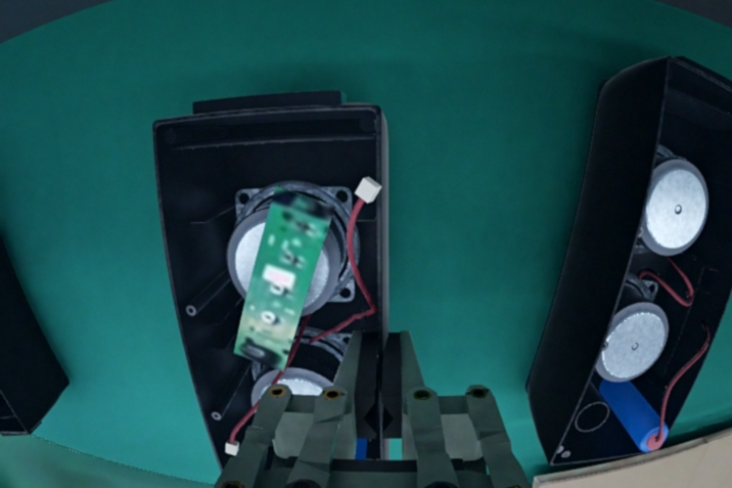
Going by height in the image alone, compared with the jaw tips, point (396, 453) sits lower.
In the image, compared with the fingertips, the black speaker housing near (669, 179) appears higher.
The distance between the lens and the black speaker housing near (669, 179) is 17.6 centimetres.
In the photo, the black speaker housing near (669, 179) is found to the right of the gripper.
